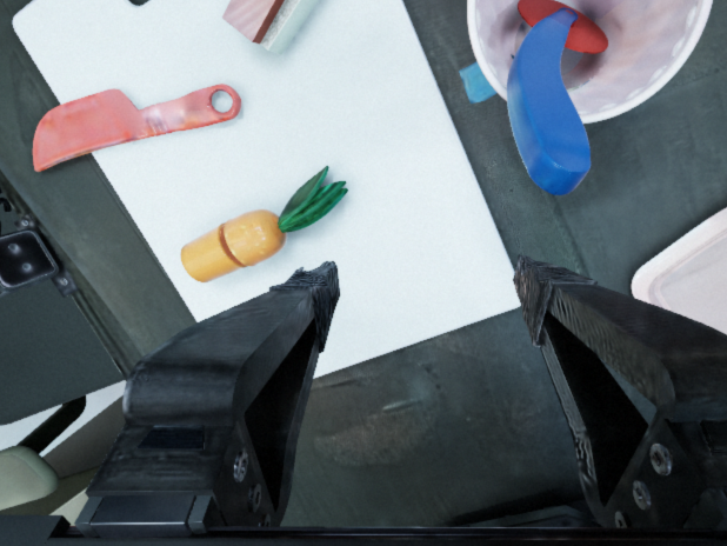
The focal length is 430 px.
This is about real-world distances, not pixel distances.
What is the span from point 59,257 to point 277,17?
30.7cm

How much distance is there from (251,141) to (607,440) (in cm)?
31.2

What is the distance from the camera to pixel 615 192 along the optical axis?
0.289m

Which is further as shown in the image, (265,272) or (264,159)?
(265,272)

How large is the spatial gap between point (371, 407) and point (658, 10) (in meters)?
0.349

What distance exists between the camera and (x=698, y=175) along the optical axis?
272 millimetres

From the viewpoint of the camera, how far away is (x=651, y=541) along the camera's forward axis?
0.058 m

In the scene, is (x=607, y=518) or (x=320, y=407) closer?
(x=607, y=518)

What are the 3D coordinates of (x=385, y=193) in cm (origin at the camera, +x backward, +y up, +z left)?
(-32.5, 6.1, -1.9)

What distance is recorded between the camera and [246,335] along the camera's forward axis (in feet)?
0.303

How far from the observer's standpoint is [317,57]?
12.06 inches

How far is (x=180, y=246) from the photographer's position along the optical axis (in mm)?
385

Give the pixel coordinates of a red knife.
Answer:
(54, 130)

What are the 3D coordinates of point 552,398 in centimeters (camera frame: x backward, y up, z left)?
(-35.1, -10.5, -16.2)

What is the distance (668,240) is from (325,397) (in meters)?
0.311

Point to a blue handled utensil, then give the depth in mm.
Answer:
[554, 127], 162 mm

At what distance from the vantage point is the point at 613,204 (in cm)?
29.1

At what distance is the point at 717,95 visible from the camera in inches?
10.05

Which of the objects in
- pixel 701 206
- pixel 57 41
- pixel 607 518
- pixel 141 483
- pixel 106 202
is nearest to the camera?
pixel 141 483
